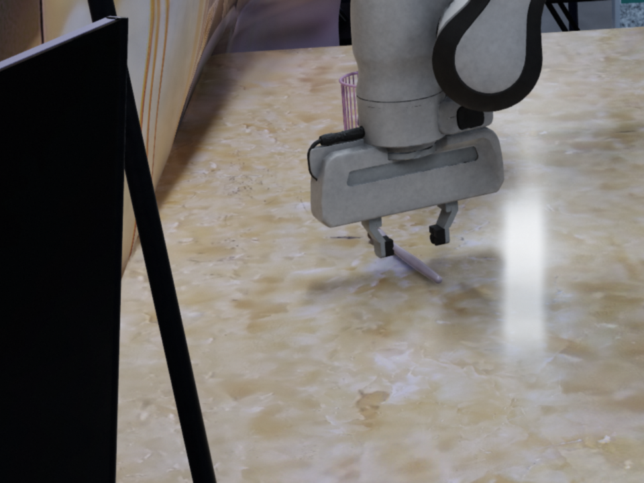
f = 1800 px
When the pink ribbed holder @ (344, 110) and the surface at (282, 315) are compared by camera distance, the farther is the pink ribbed holder @ (344, 110).
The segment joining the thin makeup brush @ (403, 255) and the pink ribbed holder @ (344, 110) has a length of 0.40 metres.
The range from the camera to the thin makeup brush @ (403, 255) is 1.84 metres.
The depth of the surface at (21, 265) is 0.74 metres.
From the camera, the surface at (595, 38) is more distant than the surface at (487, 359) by 1.12 metres.
